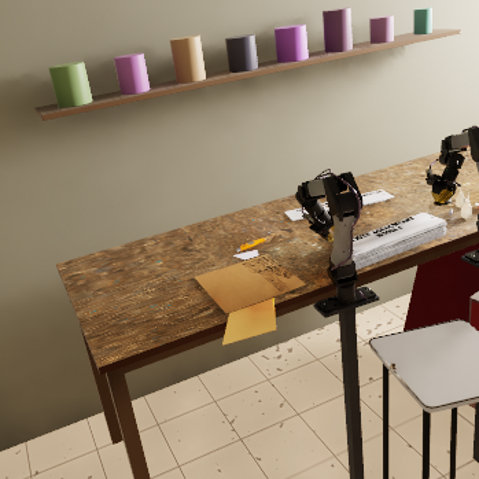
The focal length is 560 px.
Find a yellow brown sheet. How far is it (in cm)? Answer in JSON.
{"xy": [265, 321], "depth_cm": 187.6}
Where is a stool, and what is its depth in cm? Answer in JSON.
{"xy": [444, 356], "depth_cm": 196.5}
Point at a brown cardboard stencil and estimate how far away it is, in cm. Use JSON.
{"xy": [272, 279], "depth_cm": 212.8}
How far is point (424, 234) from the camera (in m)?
2.227
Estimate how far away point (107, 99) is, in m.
2.426
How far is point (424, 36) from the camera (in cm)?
292.4
